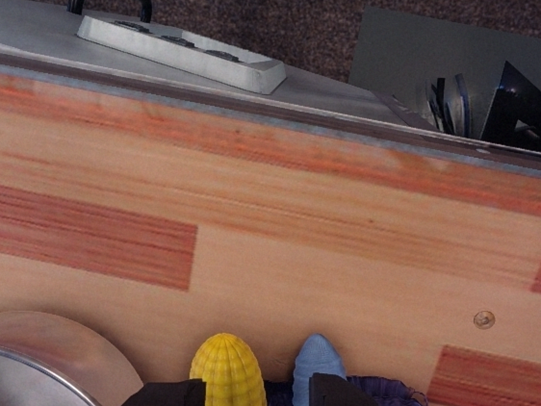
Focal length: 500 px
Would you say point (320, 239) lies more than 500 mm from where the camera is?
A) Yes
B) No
B
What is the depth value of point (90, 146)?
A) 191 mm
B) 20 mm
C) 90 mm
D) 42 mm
A
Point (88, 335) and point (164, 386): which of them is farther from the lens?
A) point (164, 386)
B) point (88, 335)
B
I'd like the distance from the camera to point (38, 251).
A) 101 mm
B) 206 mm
B
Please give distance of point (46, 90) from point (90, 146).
25 mm
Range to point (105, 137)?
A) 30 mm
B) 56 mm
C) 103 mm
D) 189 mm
D
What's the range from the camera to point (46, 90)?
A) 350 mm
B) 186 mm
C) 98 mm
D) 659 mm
B
